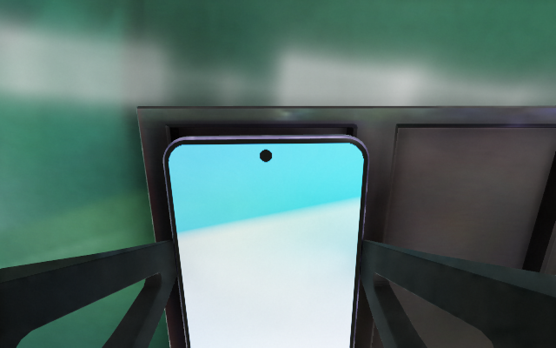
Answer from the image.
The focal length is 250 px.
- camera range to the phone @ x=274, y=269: 10 centimetres
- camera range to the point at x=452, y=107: 10 centimetres
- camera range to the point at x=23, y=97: 12 centimetres
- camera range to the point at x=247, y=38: 12 centimetres
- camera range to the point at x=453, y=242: 13 centimetres
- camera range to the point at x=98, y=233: 14 centimetres
